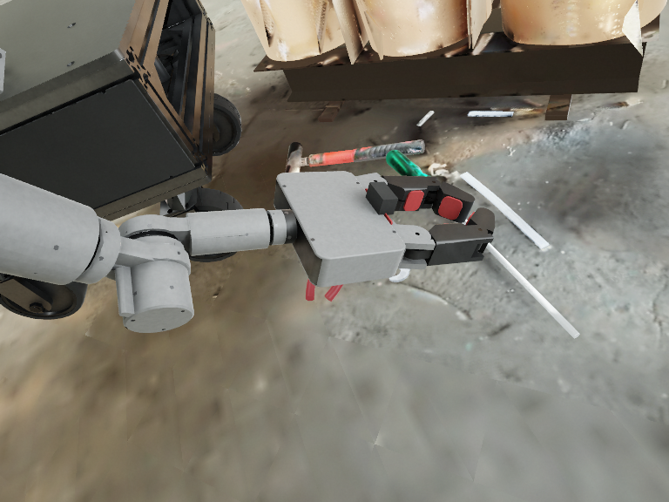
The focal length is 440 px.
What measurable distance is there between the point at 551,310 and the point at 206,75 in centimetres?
63.5

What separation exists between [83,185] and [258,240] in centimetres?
24.0

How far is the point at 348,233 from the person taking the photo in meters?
0.516

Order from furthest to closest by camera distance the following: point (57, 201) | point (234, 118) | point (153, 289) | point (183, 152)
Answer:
point (234, 118) > point (183, 152) > point (153, 289) > point (57, 201)

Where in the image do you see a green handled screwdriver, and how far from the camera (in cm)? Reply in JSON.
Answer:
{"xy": [556, 315], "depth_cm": 55.7}

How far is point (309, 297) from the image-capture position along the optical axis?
2.298 ft

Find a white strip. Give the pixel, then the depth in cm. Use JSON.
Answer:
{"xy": [492, 198], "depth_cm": 71.6}

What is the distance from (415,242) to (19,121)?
46.1 centimetres

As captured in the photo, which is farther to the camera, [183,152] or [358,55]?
[358,55]

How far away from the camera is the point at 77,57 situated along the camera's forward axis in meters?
0.477

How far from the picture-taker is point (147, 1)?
0.584m

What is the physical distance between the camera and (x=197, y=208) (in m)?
0.695

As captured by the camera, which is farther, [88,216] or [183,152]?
[183,152]

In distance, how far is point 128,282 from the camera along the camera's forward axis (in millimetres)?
418

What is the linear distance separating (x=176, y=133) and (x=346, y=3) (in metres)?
0.491

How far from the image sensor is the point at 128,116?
0.497m

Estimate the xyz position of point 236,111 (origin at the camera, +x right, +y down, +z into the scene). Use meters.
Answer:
(-0.214, -0.306, 0.970)

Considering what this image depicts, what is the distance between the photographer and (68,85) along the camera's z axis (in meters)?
0.465

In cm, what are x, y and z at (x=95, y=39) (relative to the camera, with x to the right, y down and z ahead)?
(-26.7, -23.6, 49.5)
